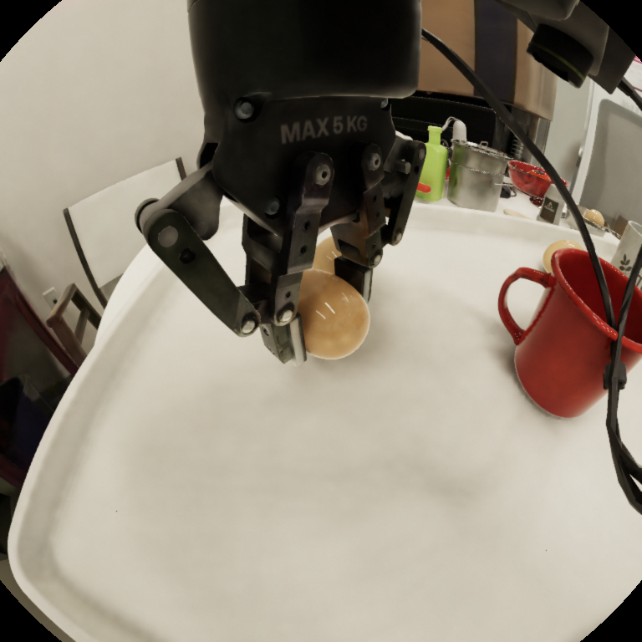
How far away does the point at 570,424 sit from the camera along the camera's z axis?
13.3cm

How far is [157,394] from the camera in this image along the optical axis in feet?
0.57

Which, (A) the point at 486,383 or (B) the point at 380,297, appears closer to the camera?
(A) the point at 486,383

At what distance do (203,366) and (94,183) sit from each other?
0.99m

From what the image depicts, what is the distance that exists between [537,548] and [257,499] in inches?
6.20

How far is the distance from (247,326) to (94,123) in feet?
3.50

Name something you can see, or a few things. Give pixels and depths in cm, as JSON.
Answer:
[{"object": "metal container", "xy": [479, 160], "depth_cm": 31.7}, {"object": "steel pot", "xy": [483, 196], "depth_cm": 35.0}, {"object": "red cup", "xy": [567, 339], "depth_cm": 11.2}]

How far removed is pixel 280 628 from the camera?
0.07 m

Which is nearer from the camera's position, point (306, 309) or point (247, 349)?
point (306, 309)

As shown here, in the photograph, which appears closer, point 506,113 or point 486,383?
point 506,113

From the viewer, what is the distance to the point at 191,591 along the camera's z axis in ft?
0.28

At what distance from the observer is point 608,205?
0.50 metres

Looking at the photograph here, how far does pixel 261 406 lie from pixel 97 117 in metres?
1.07

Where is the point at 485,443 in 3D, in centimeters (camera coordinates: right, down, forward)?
(9.7, 7.2, 13.7)

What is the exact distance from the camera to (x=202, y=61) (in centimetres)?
4.9

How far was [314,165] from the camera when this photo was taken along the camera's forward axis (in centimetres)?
7.7

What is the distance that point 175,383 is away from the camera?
181 millimetres

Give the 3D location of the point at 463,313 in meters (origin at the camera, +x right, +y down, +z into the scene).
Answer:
(0.118, -0.007, 0.215)
